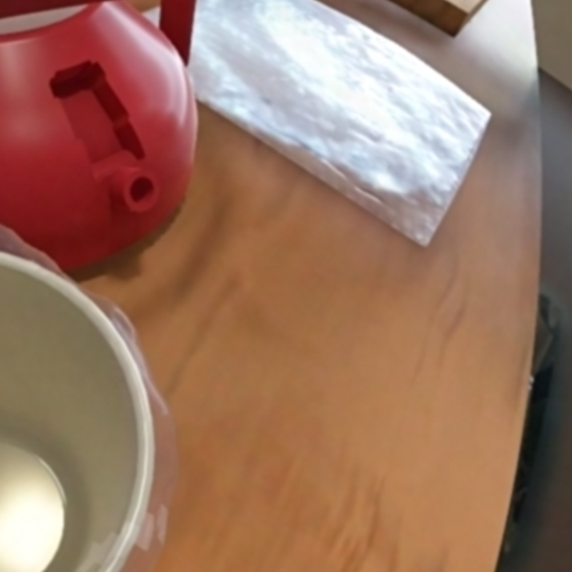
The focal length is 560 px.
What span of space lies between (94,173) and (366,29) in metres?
0.245

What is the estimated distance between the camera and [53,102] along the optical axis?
0.487ft

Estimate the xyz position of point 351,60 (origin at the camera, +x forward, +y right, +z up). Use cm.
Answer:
(29.7, 3.8, 12.5)

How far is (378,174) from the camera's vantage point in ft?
0.816

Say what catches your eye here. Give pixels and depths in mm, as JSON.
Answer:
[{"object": "red rounded container", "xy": [1, 49], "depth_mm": 141}, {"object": "white rectangular sheet", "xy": [368, 122], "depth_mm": 270}]

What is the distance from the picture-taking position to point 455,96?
323mm

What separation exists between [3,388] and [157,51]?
0.425 ft

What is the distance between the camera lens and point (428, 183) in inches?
10.17

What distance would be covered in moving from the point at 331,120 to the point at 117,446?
21.1cm

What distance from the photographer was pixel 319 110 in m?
0.260

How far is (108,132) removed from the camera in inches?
6.59

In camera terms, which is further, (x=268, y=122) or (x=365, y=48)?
(x=365, y=48)

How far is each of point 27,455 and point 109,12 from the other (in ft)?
0.466

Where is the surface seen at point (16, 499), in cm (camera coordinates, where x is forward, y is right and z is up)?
(10.5, -5.8, -4.5)

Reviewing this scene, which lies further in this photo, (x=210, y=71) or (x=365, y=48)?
(x=365, y=48)

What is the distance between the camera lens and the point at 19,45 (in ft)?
0.471

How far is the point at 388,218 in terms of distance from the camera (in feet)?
0.792
